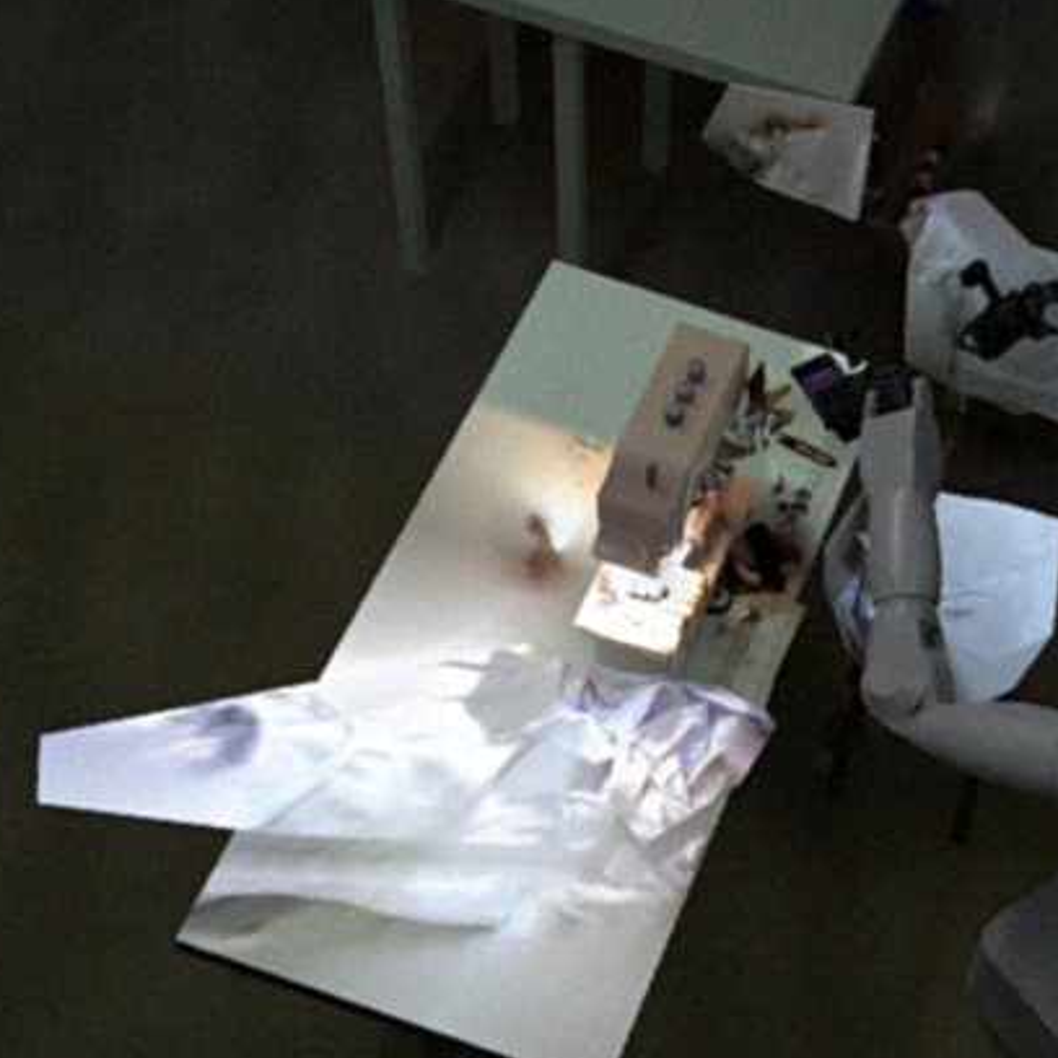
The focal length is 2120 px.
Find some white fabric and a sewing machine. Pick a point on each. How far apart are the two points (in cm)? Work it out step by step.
White fabric: at (662, 776), depth: about 287.1 cm
Sewing machine: at (685, 405), depth: about 282.3 cm
Offset across the image: about 49.5 cm
Depth offset = 287.1 - 282.3 = 4.8 cm
Straight-line distance = sqrt(offset across the image^2 + depth offset^2) = sqrt(49.5^2 + 4.8^2) = 49.7 cm
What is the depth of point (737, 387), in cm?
291.4
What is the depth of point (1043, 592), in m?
3.293
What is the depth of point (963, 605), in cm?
326.6
